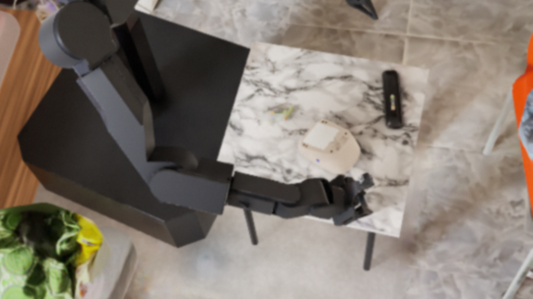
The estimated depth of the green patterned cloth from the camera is 1.88 metres.
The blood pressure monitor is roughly 0.14 metres across.
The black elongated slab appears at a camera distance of 1.86 metres.
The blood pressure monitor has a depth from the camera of 1.79 metres.
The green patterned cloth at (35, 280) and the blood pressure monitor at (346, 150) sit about 0.83 metres from each other.
